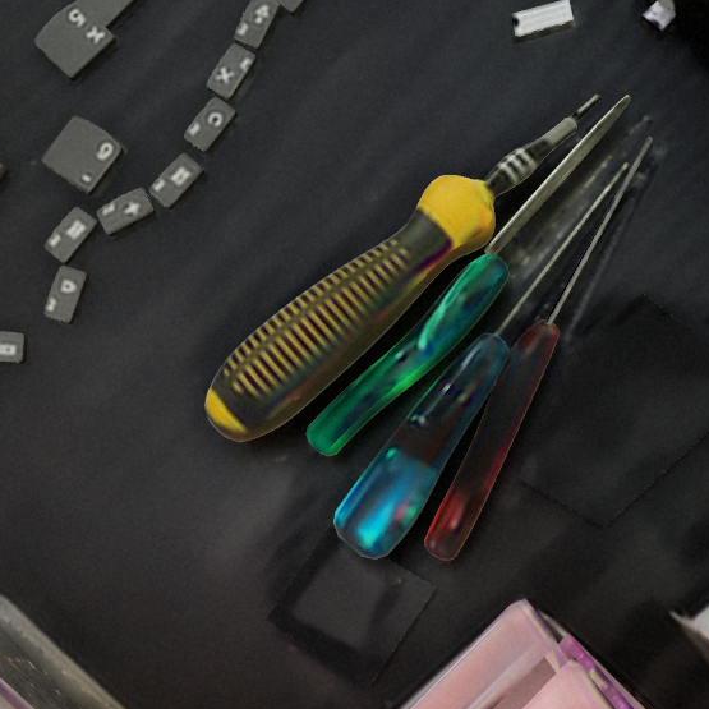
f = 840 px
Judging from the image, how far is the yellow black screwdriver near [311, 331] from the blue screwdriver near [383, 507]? 0.041 meters
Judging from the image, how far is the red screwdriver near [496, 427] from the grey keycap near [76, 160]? 0.120 meters
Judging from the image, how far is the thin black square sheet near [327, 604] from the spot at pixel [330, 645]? 0.009 meters
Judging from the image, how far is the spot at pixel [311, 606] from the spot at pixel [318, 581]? 0.006 meters
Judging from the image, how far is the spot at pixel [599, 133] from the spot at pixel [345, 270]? 0.067 meters
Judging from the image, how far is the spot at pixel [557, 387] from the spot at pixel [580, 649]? 0.057 meters
